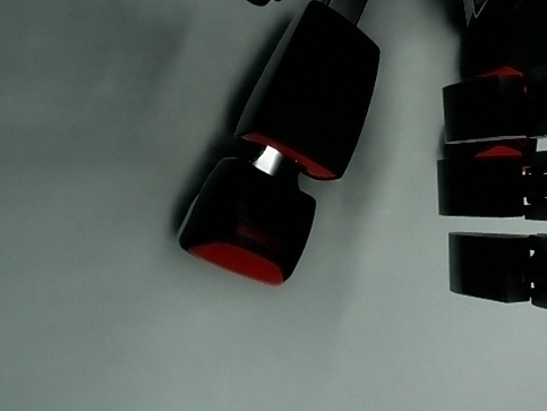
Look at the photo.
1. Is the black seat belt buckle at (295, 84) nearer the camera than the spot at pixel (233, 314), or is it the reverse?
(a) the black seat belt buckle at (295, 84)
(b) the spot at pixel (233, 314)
(a)
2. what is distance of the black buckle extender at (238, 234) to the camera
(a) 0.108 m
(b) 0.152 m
(b)
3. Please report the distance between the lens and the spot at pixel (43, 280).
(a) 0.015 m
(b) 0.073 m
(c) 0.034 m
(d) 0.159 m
(d)
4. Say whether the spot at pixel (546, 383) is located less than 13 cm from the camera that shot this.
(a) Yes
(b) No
(b)
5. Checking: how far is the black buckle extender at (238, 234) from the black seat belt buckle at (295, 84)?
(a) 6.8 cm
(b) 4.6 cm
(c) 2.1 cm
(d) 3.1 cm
(a)
